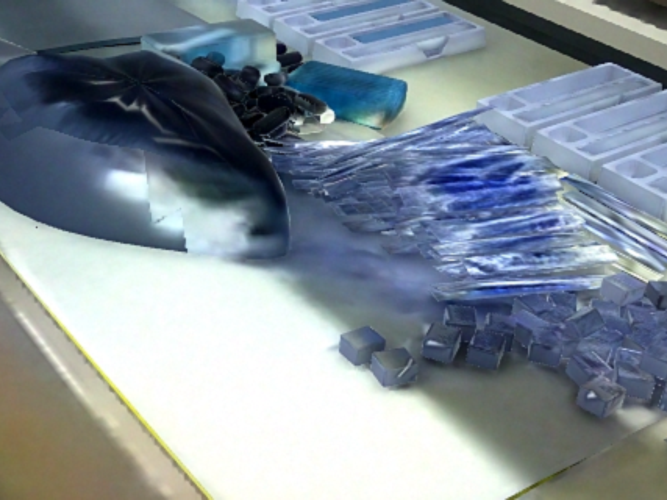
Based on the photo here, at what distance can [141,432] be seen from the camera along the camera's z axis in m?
0.824

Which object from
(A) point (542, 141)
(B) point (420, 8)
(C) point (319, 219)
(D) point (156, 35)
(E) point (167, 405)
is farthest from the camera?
(B) point (420, 8)

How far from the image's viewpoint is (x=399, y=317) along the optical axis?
939mm

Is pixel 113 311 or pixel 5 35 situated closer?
pixel 113 311

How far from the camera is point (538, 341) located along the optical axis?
2.920 feet

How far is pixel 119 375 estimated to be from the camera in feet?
2.828

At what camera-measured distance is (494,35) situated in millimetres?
1632

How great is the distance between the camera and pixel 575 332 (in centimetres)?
90.6

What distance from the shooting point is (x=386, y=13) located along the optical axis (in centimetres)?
161.8

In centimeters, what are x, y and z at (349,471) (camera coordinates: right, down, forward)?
(1.1, 15.5, 77.3)

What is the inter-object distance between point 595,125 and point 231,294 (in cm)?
58.9

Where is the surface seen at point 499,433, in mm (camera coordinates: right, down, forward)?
(122, 135, 811)

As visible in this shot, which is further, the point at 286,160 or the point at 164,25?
the point at 164,25

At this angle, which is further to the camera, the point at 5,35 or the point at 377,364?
the point at 5,35

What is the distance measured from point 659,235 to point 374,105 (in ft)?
1.228

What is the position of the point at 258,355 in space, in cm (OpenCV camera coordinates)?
(-6.0, 8.5, 88.5)

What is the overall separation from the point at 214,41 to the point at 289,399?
69.0cm

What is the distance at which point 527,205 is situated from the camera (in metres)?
1.074

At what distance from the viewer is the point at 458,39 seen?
1557 millimetres

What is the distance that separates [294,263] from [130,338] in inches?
6.99

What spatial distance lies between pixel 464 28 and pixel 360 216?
0.573m

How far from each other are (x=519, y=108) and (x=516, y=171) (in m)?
0.283

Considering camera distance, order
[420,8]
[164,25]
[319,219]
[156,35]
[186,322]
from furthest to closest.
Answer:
[420,8], [164,25], [156,35], [319,219], [186,322]
